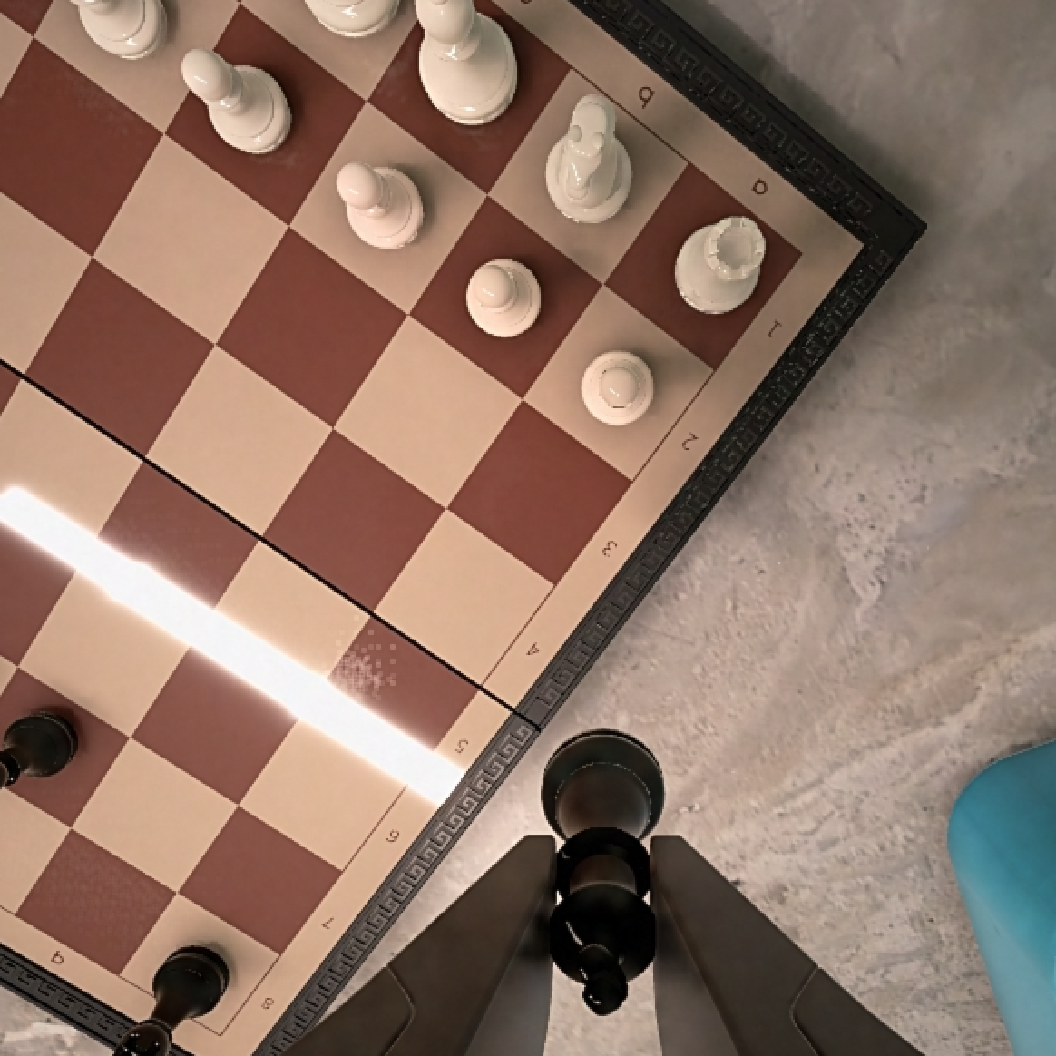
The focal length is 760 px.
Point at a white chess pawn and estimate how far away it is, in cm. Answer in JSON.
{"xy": [245, 120], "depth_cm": 15.4}
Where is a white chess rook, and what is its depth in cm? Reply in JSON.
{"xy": [717, 273], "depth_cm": 14.4}
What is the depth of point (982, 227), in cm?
18.3
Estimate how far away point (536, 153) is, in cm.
16.4
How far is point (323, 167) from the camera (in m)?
0.164
